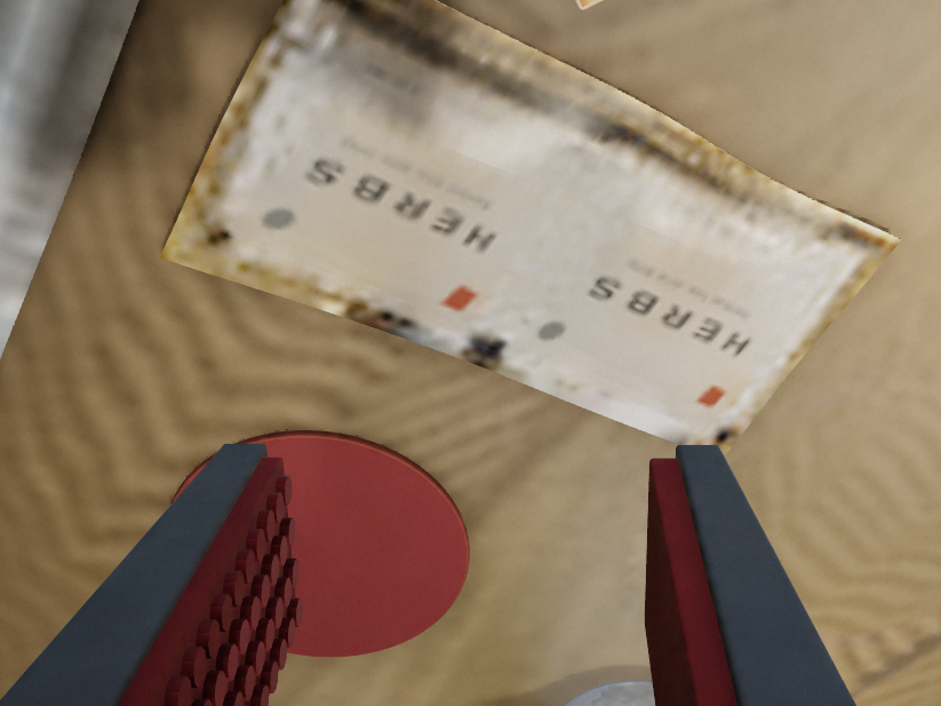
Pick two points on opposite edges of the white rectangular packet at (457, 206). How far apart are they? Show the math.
True size ≈ 15.6 cm
Endpoints: (233, 96), (792, 370)
Size in the image = √((792 − 233)² + (370 − 96)²) = 623 px
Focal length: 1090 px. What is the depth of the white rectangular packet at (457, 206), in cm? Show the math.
Depth = focal length × true size / size in the image = 1090 × 15.6 / 623 = 27.3 cm
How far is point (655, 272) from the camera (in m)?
0.270
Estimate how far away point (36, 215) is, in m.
0.262
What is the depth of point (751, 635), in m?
0.086
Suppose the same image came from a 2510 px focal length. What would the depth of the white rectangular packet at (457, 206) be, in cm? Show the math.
Depth = focal length × true size / size in the image = 2510 × 15.6 / 623 = 62.9 cm
